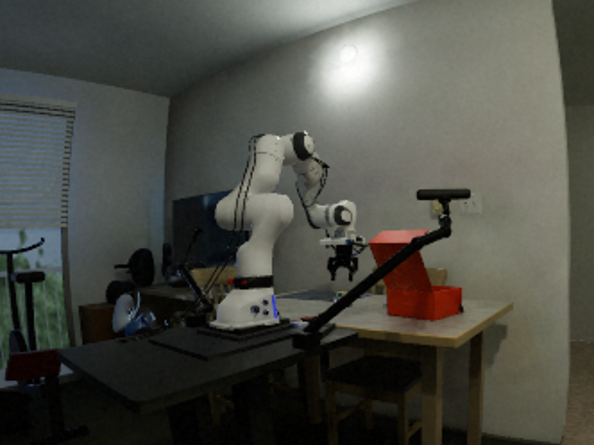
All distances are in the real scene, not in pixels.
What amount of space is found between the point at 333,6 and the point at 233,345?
207.9 cm

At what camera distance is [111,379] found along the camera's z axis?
2.701 ft

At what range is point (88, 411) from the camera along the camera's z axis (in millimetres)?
2402

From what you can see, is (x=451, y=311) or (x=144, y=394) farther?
(x=451, y=311)

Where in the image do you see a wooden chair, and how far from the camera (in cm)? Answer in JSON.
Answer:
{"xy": [398, 372], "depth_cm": 177.2}

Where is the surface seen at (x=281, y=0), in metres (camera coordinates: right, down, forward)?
(-0.154, -1.305, 2.283)

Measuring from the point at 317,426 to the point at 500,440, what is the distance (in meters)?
1.010

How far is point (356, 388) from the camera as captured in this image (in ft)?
5.737

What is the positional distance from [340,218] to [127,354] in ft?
3.288

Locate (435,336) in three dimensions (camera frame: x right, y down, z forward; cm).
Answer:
(39.0, 32.7, 112.2)

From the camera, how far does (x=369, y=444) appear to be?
1.902 meters

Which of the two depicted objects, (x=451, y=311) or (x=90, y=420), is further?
(x=90, y=420)

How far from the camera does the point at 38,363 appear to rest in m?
2.004

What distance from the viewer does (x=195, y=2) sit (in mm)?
2268

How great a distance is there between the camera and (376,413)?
2257 millimetres

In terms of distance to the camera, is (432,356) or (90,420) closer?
(432,356)

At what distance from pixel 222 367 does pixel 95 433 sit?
1789 millimetres

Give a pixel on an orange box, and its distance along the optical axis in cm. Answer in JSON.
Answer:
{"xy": [412, 295], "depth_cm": 141.1}

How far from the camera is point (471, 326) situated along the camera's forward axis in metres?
1.218
